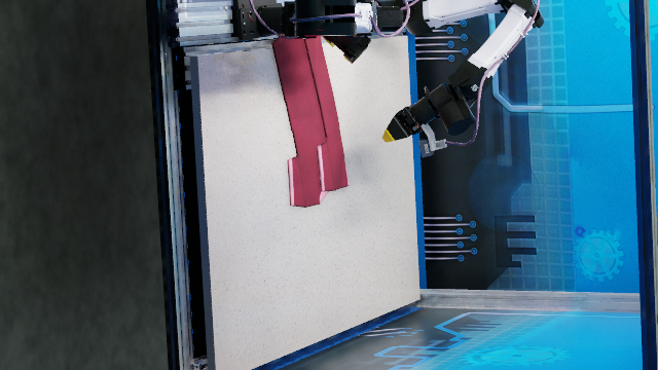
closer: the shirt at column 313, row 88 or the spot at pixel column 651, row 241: the spot at pixel column 651, row 241
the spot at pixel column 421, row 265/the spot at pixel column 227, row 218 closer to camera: the spot at pixel column 227, row 218
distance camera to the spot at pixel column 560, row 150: 495 centimetres
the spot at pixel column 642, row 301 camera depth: 359 centimetres
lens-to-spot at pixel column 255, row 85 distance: 426 centimetres
